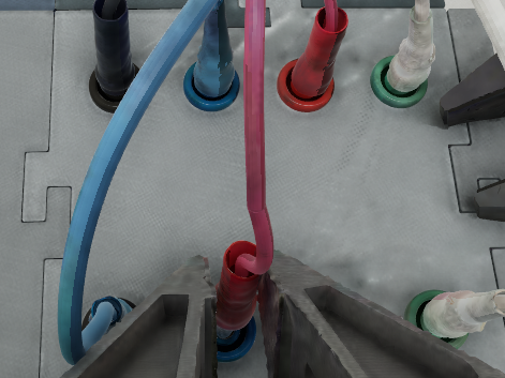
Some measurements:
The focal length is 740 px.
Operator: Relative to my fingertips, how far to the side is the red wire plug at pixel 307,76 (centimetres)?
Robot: Estimate: 2.0 centimeters to the right.
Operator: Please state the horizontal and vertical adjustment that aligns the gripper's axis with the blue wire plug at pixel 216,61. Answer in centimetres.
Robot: Move the gripper 0.1 centimeters to the left and 3.2 centimeters up.
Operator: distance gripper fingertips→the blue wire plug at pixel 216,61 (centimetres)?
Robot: Distance is 4.8 centimeters.
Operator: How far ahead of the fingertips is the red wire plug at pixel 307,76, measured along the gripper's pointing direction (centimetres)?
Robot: Estimated 4.2 centimeters.
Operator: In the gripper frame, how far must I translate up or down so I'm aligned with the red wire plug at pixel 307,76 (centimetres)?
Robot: Move 2.6 centimeters up.
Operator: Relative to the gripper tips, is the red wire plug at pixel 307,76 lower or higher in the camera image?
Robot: The red wire plug at pixel 307,76 is higher in the camera image.
